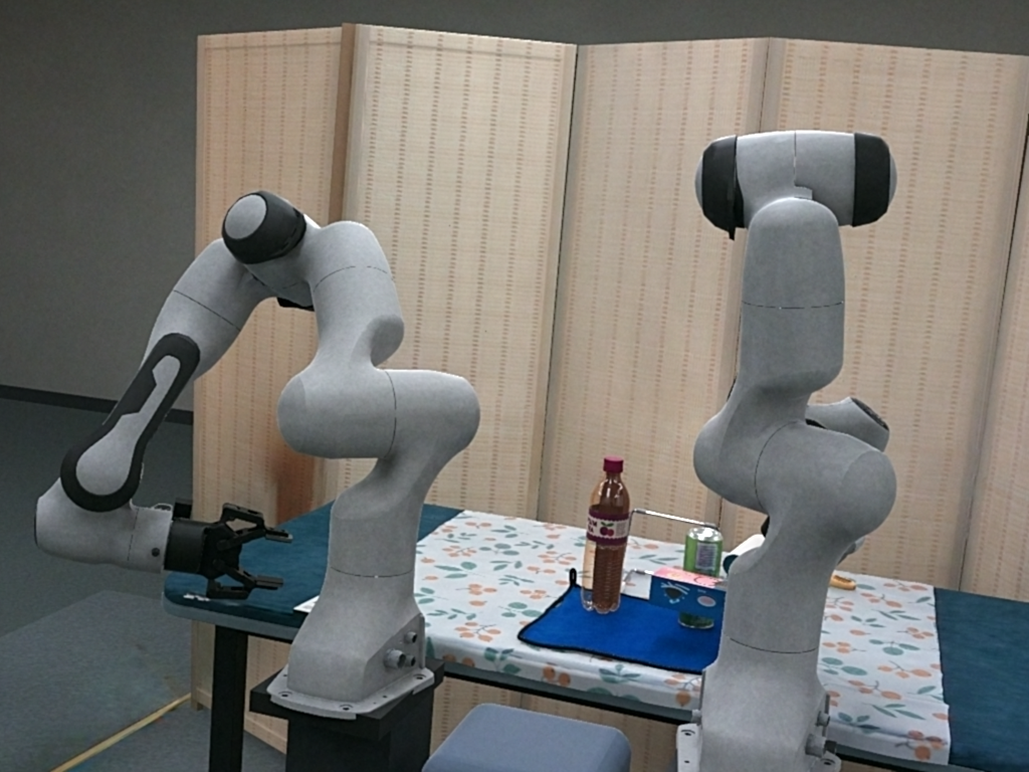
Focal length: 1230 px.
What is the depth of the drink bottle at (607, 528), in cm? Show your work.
Actual span ≈ 21.7 cm
Opposite edges: (598, 612), (613, 473)
Span in the image = sqrt((613 - 598)^2 + (612 - 473)^2) = 140 px
Depth = focal length * actual span / span in the image = 1230 * 21.7 / 140 = 190.7 cm
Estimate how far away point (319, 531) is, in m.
2.268
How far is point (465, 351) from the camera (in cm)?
277.0
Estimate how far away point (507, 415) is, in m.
2.797
